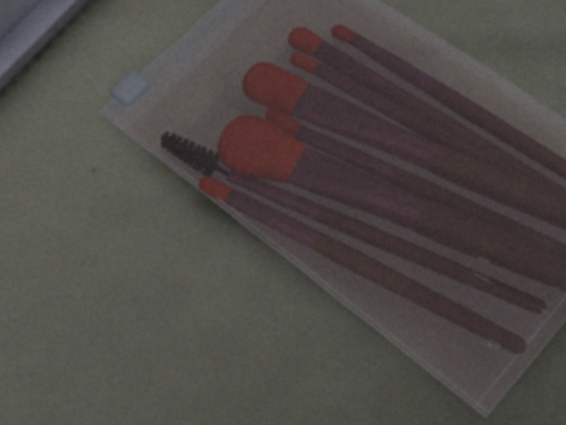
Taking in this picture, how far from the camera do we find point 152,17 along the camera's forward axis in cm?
36.6

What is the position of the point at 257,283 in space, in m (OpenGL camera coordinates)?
(-0.007, -0.019, -0.322)

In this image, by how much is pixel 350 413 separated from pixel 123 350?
0.207 ft

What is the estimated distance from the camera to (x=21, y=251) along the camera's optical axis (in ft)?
1.09

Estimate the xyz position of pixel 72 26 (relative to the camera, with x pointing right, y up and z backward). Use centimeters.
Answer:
(-6.6, 5.9, -36.7)

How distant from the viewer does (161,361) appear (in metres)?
0.31

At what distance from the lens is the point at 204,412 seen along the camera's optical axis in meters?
0.31

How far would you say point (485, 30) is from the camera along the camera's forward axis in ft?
1.16

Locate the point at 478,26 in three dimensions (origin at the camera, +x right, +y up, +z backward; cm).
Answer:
(6.0, 5.7, -35.5)

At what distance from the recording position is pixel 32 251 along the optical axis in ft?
1.09

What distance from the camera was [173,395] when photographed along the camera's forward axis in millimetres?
309

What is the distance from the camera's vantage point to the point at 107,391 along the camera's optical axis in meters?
0.31

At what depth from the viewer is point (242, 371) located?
31.1 centimetres

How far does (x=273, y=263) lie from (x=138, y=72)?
0.255 ft

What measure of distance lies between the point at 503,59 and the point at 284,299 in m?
0.10
